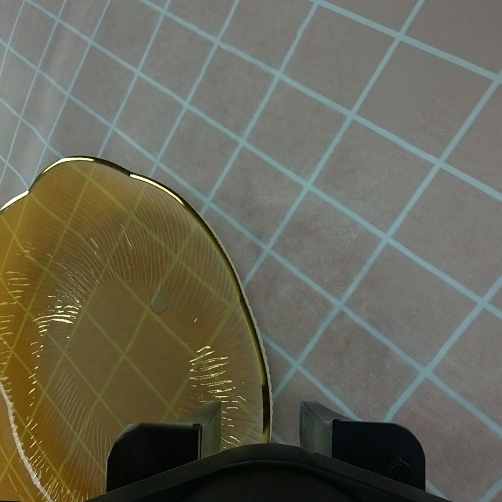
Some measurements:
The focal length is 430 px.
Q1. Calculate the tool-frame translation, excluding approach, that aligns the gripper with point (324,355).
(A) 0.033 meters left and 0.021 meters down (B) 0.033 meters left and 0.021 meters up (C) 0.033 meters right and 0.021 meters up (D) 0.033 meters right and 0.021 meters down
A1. C

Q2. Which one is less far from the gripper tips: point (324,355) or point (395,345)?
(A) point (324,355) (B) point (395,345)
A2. A

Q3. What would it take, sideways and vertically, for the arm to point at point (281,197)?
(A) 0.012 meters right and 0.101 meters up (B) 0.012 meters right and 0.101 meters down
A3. A

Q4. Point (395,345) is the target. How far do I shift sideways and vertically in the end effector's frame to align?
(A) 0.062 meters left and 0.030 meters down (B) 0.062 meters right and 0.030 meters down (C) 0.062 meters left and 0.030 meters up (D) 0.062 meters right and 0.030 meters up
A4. D

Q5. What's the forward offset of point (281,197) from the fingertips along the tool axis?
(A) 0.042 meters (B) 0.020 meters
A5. A

